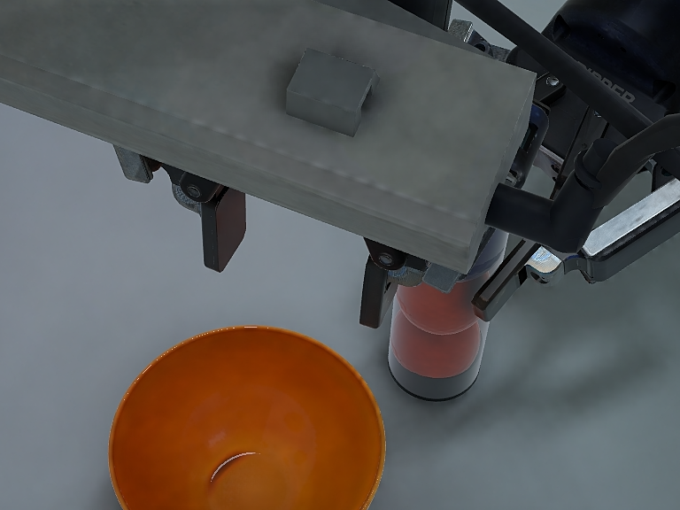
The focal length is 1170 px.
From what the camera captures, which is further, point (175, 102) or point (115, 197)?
point (115, 197)

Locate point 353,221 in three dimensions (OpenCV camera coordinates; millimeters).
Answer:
(3, -6, 227)

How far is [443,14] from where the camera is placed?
0.305 metres

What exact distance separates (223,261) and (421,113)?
20.9 centimetres

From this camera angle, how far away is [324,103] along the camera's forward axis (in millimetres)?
215

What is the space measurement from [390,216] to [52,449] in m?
0.368

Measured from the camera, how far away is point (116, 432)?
0.491 m

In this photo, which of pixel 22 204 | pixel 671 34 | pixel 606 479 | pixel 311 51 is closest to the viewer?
pixel 311 51

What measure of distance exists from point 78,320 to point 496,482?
0.219 m

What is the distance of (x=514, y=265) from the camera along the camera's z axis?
0.491 metres

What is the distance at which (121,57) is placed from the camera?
0.754 feet

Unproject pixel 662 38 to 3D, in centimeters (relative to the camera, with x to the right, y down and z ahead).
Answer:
(13.5, -9.1, 49.1)

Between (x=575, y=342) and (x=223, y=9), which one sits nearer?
(x=223, y=9)

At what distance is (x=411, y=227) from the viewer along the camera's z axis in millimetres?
217

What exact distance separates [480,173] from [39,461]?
0.379 meters

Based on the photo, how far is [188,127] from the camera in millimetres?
224

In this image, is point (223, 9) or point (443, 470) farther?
point (443, 470)

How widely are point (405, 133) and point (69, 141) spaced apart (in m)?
0.468

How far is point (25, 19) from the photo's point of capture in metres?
0.235

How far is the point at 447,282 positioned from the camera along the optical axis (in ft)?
1.184

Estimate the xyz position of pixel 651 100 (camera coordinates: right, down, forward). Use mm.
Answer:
(134, -67, 506)

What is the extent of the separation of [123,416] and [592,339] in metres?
0.238

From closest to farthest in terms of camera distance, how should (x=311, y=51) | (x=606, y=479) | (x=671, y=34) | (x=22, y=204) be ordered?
(x=311, y=51)
(x=671, y=34)
(x=606, y=479)
(x=22, y=204)
